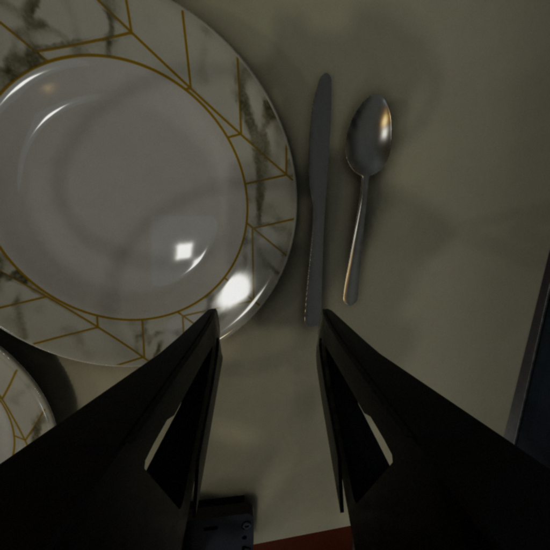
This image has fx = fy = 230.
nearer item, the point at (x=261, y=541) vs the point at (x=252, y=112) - the point at (x=252, y=112)
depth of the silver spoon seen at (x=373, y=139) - 0.186 meters
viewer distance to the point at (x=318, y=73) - 0.173 meters
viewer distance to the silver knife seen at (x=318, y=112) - 0.178 meters
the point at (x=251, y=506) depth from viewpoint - 0.248 meters
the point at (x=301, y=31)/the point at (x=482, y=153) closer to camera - the point at (x=301, y=31)
